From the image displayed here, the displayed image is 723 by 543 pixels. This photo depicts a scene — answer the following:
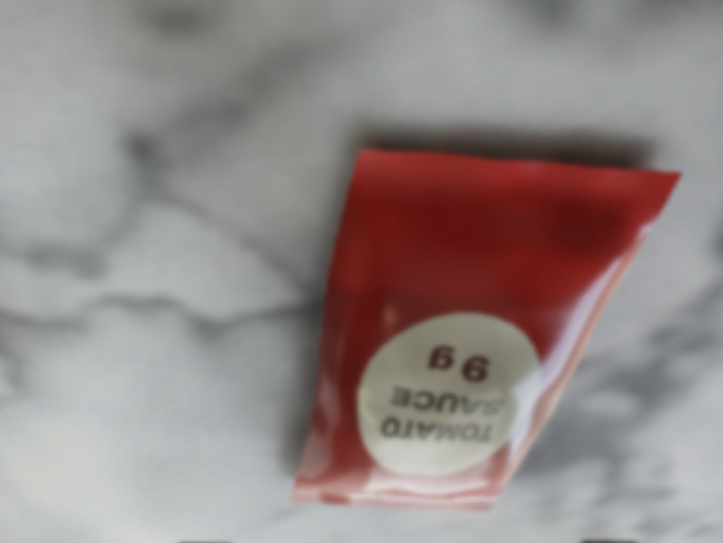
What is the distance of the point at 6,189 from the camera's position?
83mm

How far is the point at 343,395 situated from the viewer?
101mm

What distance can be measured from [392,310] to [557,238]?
0.055 ft

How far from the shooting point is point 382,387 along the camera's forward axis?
0.10 meters

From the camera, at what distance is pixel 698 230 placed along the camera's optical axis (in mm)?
88

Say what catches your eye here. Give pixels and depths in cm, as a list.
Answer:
- red sachet (474,253): 8.4 cm

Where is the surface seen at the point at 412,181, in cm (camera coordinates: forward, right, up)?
(8.1, 0.4, 0.8)

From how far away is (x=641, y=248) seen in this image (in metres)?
0.09

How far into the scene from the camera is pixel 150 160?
0.265ft

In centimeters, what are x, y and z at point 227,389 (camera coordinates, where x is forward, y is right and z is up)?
(10.9, -1.5, -1.4)

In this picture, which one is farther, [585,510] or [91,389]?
[585,510]

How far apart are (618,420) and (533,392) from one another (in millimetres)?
21

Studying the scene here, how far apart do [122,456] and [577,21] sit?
0.08 metres

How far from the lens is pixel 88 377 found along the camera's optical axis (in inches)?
4.20

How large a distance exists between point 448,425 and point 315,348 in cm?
1.7

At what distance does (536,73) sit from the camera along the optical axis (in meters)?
0.07

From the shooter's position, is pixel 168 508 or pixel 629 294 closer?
pixel 629 294

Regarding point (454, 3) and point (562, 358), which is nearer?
point (454, 3)
